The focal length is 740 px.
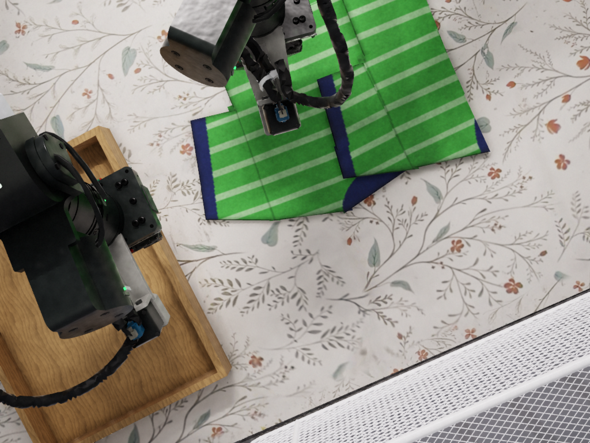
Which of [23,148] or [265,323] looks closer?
[23,148]

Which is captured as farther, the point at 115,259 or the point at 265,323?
the point at 265,323

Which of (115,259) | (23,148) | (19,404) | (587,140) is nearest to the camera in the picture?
(23,148)

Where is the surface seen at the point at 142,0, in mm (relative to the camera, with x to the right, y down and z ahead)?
(-170, -246, 818)

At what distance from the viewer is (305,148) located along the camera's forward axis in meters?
0.813

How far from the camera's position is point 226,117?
81.5 cm

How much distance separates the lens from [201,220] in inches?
32.53

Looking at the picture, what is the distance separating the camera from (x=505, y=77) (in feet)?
2.642

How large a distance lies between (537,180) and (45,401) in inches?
21.66

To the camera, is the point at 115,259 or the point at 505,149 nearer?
the point at 115,259

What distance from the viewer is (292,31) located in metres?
0.660

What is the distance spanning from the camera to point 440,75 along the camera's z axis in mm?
799

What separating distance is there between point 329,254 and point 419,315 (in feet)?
0.396

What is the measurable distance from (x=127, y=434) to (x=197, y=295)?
18.0 cm

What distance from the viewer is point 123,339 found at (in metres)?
0.831

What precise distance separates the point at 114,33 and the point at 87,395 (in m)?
0.409

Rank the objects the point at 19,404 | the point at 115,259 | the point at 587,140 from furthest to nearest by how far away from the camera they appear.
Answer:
the point at 587,140
the point at 115,259
the point at 19,404

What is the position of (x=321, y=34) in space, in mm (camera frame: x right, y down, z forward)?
(29, -205, 807)

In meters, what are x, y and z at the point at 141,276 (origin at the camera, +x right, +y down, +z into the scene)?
(-0.134, 0.047, 0.640)

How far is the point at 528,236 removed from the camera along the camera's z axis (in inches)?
31.96

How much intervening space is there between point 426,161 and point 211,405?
1.197ft

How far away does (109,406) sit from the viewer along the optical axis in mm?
835

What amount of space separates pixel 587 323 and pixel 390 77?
44.9cm
